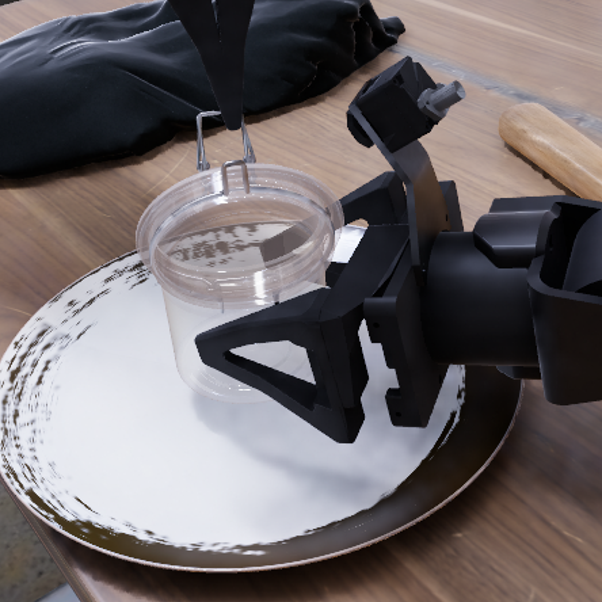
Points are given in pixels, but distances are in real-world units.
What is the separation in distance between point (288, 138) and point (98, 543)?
15.64 inches

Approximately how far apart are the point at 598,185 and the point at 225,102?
32.2 centimetres

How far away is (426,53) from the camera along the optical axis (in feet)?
2.74

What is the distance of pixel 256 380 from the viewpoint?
42.9 cm

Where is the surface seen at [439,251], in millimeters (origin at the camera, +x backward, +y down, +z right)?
(-406, -20, 57)

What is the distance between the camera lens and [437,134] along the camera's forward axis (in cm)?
71.3

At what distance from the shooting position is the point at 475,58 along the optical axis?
818 millimetres

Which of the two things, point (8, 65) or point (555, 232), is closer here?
point (555, 232)

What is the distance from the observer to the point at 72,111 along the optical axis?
711 mm

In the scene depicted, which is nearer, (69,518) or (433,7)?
(69,518)

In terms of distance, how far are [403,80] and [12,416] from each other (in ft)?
0.82

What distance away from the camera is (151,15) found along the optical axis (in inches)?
33.36

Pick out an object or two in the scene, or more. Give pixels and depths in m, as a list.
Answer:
- hammer (568, 163): 0.617 m
- clear container (237, 256): 0.365 m

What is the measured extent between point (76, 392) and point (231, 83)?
225 millimetres

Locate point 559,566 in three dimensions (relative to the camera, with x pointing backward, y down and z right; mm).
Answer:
(-399, 106, 103)

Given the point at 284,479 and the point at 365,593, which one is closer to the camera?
the point at 365,593

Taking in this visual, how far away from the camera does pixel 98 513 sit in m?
0.43

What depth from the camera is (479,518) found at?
1.384ft
